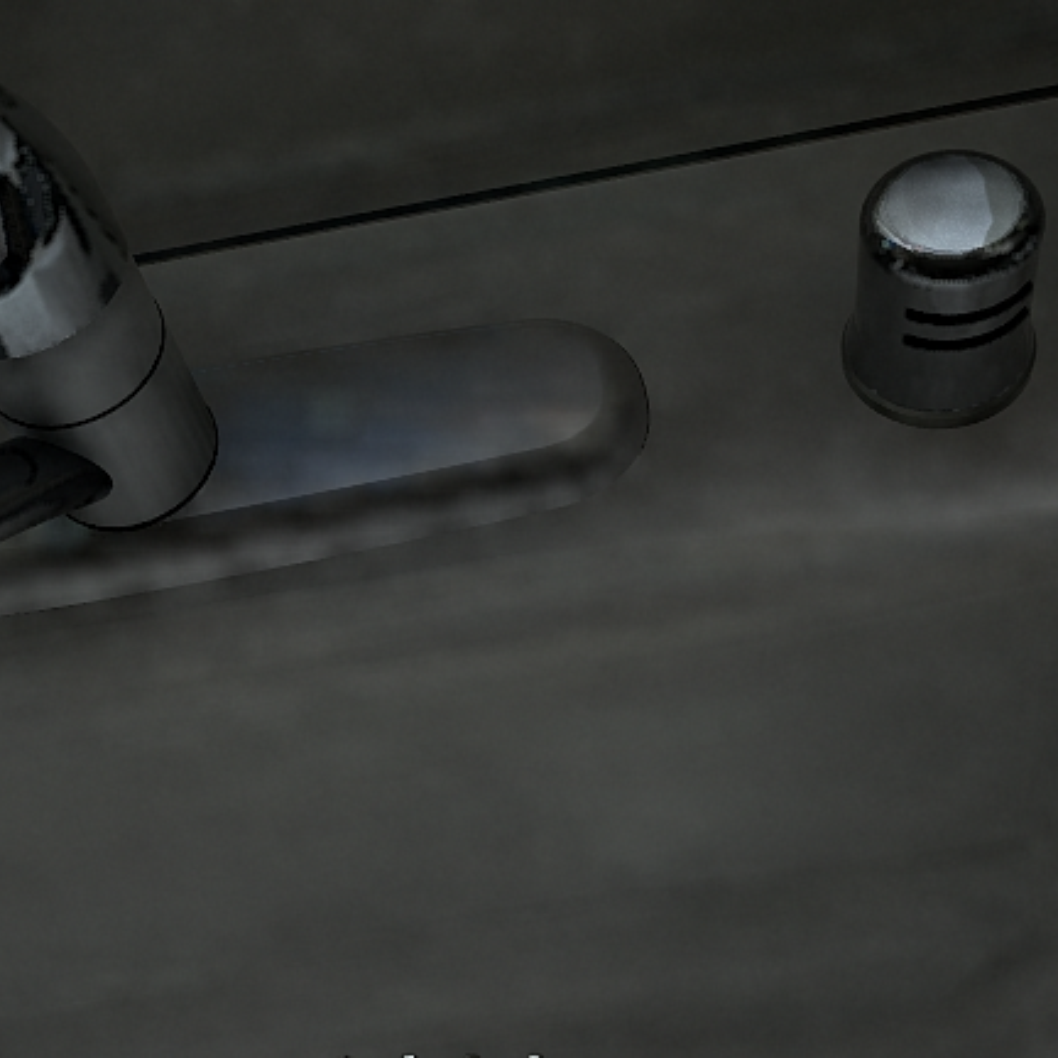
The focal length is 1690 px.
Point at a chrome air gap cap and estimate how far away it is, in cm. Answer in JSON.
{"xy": [953, 302], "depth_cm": 37.5}
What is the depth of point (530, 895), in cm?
50.8
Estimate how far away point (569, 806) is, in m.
0.468
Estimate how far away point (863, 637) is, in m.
0.412
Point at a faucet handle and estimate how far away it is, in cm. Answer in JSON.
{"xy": [20, 282], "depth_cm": 34.1}
